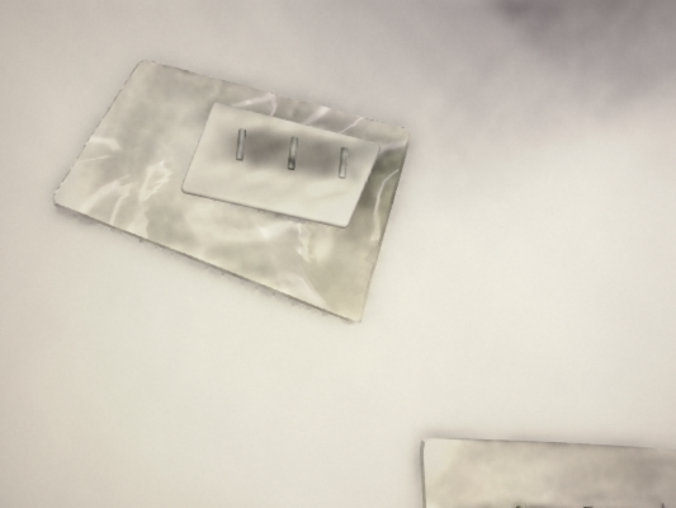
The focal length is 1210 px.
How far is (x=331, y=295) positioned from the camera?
1.539 ft

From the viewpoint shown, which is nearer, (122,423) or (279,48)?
(122,423)

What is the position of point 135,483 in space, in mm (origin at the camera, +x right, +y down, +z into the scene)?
(-76, 86, 454)

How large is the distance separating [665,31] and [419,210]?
0.129 meters

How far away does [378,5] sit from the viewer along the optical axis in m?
0.506

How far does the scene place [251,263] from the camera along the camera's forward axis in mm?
472

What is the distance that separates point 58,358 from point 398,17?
0.196m

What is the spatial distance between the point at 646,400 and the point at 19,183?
0.855 feet

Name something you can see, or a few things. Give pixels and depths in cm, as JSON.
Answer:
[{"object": "small packet", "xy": [227, 160], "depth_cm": 48.1}]

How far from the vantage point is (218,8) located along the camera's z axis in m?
0.507

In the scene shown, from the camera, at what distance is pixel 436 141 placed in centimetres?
48.9

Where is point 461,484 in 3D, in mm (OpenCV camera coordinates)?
(46, 86, 448)

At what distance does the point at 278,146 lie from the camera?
0.482m

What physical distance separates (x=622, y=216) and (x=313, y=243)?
0.403 feet

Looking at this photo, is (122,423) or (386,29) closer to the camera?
(122,423)

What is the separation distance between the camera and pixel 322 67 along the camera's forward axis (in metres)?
0.498

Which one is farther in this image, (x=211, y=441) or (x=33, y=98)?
(x=33, y=98)

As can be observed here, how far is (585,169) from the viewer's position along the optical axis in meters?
0.484
